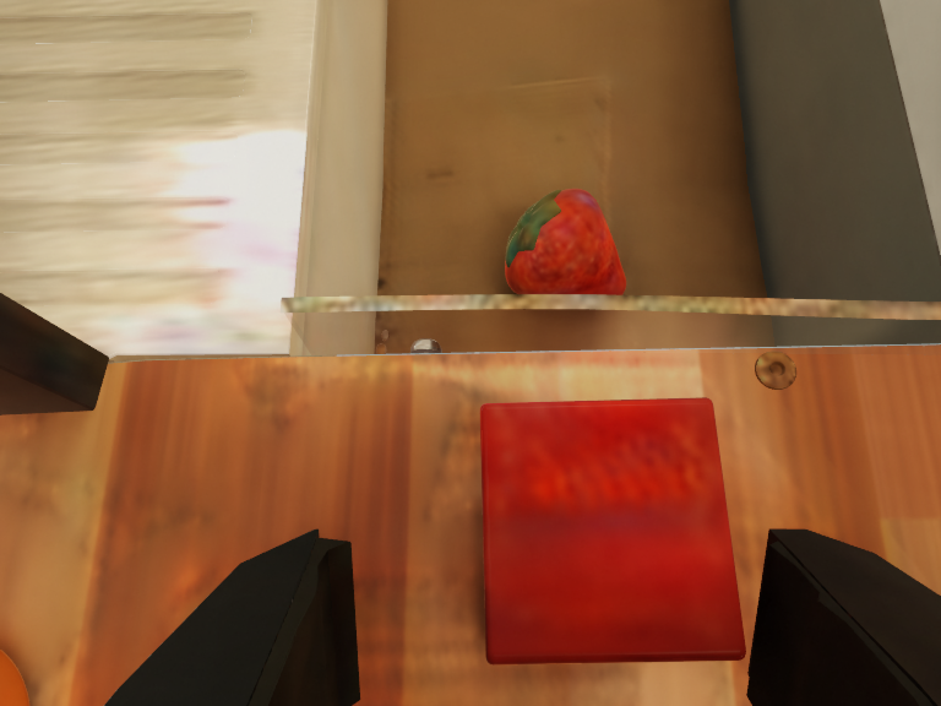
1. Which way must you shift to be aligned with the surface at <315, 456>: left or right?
left
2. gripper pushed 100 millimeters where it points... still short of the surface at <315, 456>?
no
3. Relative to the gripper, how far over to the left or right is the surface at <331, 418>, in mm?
38 millimeters to the left
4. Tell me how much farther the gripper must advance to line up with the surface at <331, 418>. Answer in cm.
6.3 centimeters
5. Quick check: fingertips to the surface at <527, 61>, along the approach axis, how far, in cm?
25.9 centimeters
